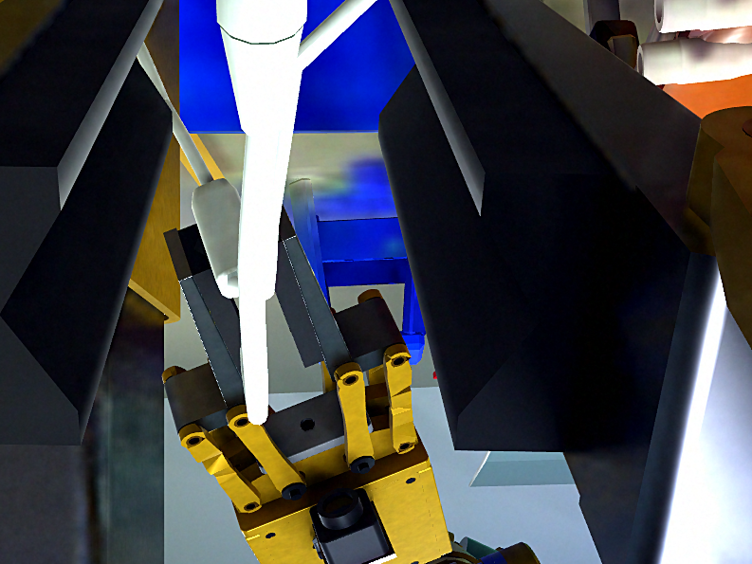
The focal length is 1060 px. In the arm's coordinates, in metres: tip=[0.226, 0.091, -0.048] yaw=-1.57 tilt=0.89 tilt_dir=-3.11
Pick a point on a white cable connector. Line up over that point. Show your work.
White cable connector: at (258, 83)
Where the gripper would land: above the picture
Error right in the picture ≈ -0.002 m
Error up in the picture ≈ -0.018 m
Picture right, in the arm's axes = (cos(yaw), sin(yaw)) = (cos(-1.57), sin(-1.57)) = (0.001, -1.000)
Picture up, in the arm's axes = (-sin(yaw), cos(yaw)) = (1.000, 0.001)
Move = error right × picture right + error up × picture up = -0.002 × (0.001, -1.000) + (-0.018) × (1.000, 0.001) = (-0.018, 0.002) m
Target = tip + move = (0.226, 0.091) + (-0.018, 0.002) = (0.208, 0.093) m
Distance to move = √((-0.018)² + 0.002²) = 0.018 m
Lined up before moving (within 0.02 m)? 0.018 < 0.02, so yes
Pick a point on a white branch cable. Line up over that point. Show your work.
White branch cable: at (253, 356)
Where the gripper would land: above the picture
Error right in the picture ≈ -0.005 m
Error up in the picture ≈ -0.083 m
Picture right, in the arm's axes = (cos(yaw), sin(yaw)) = (cos(-1.57), sin(-1.57)) = (0.001, -1.000)
Picture up, in the arm's axes = (-sin(yaw), cos(yaw)) = (1.000, 0.001)
Move = error right × picture right + error up × picture up = -0.005 × (0.001, -1.000) + (-0.083) × (1.000, 0.001) = (-0.083, 0.005) m
Target = tip + move = (0.226, 0.091) + (-0.083, 0.005) = (0.143, 0.096) m
Distance to move = √((-0.083)² + 0.005²) = 0.083 m
Lined up before moving (within 0.02 m)? 0.083 ≥ 0.02, so no
